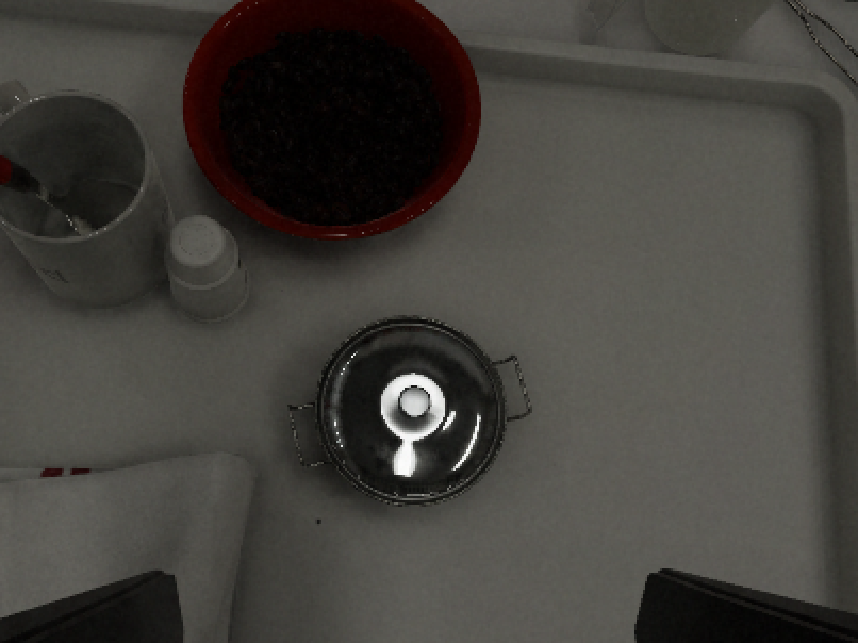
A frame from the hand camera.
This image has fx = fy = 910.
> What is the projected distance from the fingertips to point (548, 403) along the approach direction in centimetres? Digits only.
32.6
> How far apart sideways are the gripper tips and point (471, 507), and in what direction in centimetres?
right by 5.1
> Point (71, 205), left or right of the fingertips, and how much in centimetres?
left by 16.1
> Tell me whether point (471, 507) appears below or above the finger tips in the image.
above
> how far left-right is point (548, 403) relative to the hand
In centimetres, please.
right by 9.6
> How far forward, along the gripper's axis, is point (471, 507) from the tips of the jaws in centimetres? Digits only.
28.0
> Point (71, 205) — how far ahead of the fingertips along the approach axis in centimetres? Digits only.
35.9
